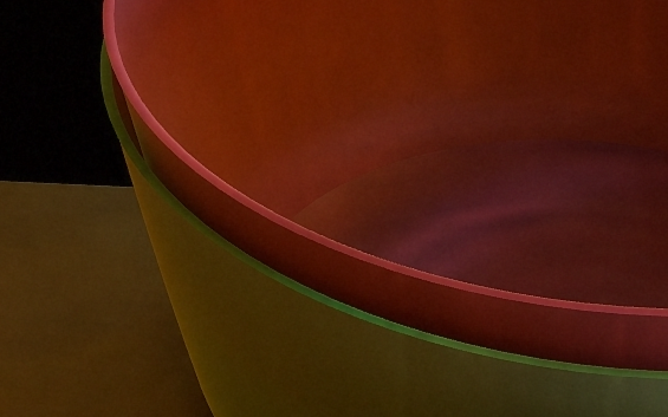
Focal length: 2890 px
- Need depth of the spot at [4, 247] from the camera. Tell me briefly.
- It's roughly 38.8 centimeters from the lens.
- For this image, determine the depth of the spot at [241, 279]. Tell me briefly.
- 30.7 centimeters or so.
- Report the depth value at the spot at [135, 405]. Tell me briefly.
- I'd say 36.1 centimeters.
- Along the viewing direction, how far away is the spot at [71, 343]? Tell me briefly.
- The depth is 37.1 centimeters.
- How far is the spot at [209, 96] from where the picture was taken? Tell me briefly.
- Depth: 36.7 centimeters.
